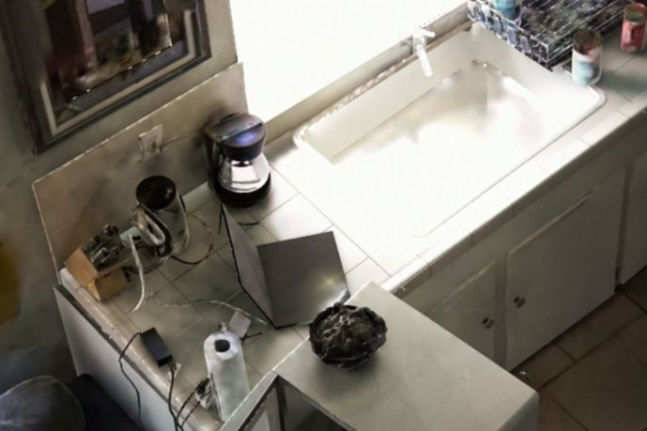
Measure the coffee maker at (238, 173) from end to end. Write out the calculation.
Physical size ~ 27.5 cm
Edge pixels: (233, 113), (241, 208)
Apparent size = sqrt((241 - 233)**2 + (208 - 113)**2) = 95 px
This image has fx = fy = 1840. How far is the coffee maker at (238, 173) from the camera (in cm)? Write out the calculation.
Depth = focal length * physical size / apparent size = 1840 * 27.5 / 95 = 532.6 cm
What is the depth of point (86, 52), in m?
4.574
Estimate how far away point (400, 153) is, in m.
5.449
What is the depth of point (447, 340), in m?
4.411
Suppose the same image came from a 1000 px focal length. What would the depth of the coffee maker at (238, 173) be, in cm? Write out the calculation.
Depth = focal length * physical size / apparent size = 1000 * 27.5 / 95 = 289.5 cm
